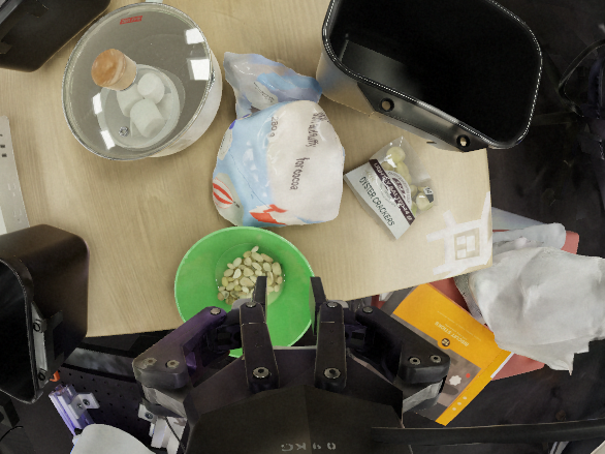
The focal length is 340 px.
Q: Which has more distance from the camera: the glass lid seen at [120, 94] or the green bowl seen at [291, 318]?
Options: the green bowl | the glass lid
A: the green bowl
Q: Which has more distance from the camera: the black landfill bin seen at [19, 340] or the white bag seen at [542, 306]?
Options: the white bag | the black landfill bin
A: the white bag
Q: Which has more distance from the camera: the spot at pixel [348, 346] or the spot at pixel [406, 356]?
Options: the spot at pixel [406, 356] | the spot at pixel [348, 346]
A: the spot at pixel [348, 346]
Q: Which has more distance from the camera: the spot at pixel [541, 254] or the spot at pixel [258, 67]?
Options: the spot at pixel [541, 254] | the spot at pixel [258, 67]
A: the spot at pixel [541, 254]
Q: Which has more distance from the camera: the spot at pixel [368, 439] or the spot at pixel [527, 103]?
Options: the spot at pixel [527, 103] | the spot at pixel [368, 439]
A: the spot at pixel [527, 103]
Q: depth from camera for the spot at pixel [239, 104]
Options: 73.4cm | 156.5cm | 34.4cm | 16.2cm
A: 34.4cm
